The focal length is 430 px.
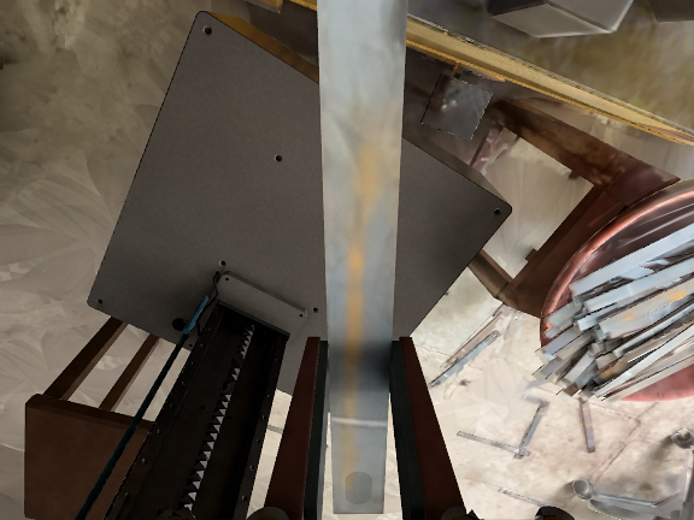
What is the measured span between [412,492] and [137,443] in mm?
790

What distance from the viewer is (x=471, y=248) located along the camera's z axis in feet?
2.457

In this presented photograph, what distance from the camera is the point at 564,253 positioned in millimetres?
686

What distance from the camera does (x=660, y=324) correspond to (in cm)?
59.7

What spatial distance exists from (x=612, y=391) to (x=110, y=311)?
889 mm

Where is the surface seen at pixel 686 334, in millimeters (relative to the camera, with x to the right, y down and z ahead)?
(472, 103, 600)

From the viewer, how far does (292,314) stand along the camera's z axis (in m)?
0.801

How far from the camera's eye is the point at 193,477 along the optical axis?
498 millimetres

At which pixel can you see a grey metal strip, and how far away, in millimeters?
(374, 51), 107 millimeters

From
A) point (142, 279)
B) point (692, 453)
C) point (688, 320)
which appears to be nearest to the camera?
point (688, 320)

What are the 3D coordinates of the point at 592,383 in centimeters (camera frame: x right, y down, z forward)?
(38.3, 19.3, 67.6)

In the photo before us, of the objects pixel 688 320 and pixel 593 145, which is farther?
pixel 593 145

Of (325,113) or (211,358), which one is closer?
(325,113)

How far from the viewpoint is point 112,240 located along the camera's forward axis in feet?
2.478

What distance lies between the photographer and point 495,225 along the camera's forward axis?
72.9cm

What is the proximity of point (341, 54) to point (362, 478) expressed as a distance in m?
0.155

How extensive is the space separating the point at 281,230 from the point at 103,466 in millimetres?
526

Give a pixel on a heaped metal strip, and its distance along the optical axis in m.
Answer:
[665, 276], 0.566 m

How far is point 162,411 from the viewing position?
21.59 inches
